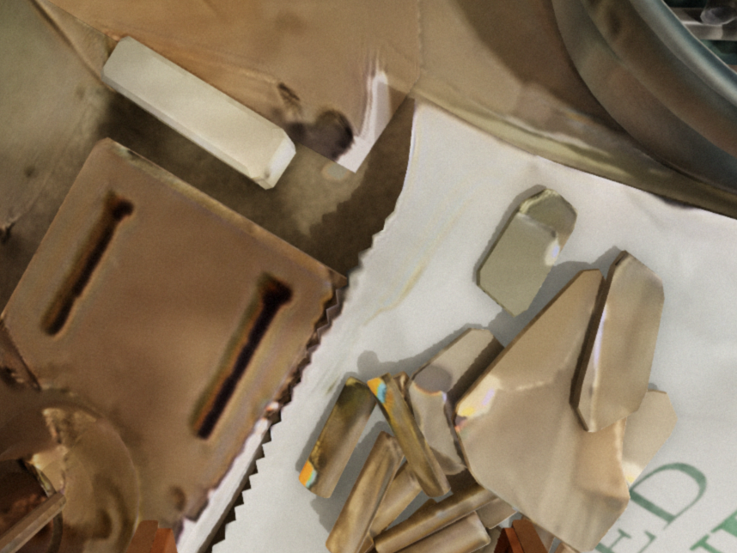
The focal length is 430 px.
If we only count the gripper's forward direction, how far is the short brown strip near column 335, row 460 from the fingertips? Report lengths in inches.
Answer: 4.4 inches
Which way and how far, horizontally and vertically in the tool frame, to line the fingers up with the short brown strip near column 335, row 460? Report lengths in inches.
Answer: 0.3 inches to the right, 4.2 inches down
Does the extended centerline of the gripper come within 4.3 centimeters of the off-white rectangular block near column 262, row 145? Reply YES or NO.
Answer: NO
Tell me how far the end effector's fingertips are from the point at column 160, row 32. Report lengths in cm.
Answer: 34.3 centimeters
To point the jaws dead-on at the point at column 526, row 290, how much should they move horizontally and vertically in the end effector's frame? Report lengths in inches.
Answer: 4.3 inches to the right, 0.5 inches down
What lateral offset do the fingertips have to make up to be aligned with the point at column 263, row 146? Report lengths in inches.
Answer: 1.3 inches to the left
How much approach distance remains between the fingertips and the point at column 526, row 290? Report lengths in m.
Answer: 0.139 meters
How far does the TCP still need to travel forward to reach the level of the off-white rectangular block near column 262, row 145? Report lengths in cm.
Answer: 20.2 centimeters
